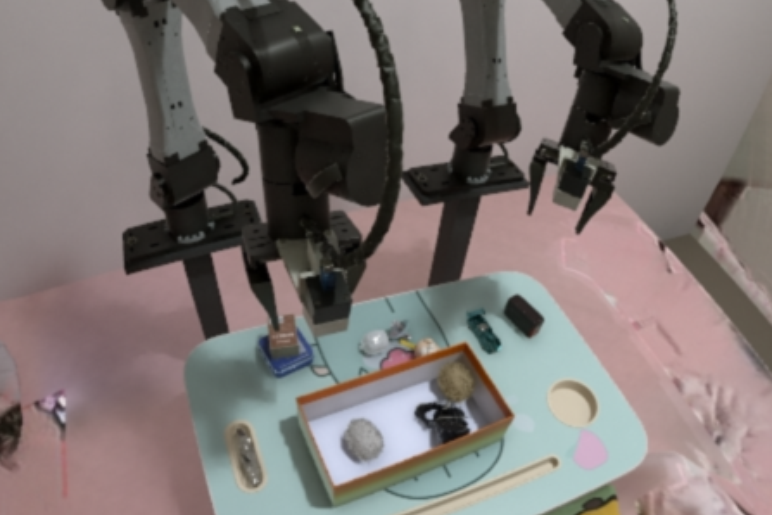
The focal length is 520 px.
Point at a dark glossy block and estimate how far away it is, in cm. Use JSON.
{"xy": [524, 310], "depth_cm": 76.9}
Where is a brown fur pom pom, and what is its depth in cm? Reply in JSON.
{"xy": [449, 382], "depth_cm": 67.5}
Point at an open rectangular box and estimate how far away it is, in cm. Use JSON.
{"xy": [420, 448], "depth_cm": 65.3}
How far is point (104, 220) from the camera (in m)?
1.007
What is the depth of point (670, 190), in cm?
182.1
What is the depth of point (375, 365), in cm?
73.3
